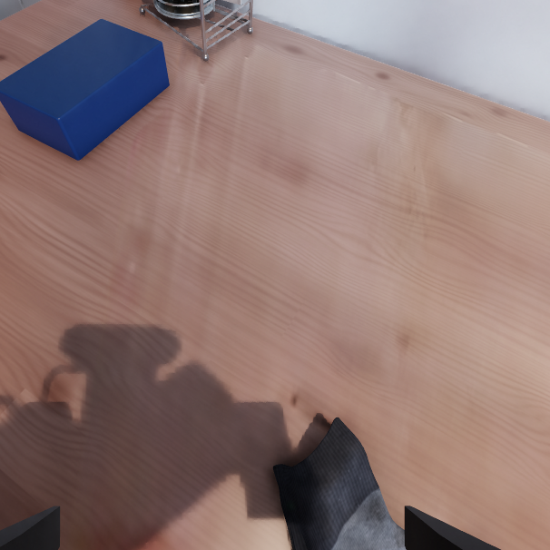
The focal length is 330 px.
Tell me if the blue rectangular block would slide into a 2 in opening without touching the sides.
no
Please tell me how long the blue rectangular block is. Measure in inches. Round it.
7 in
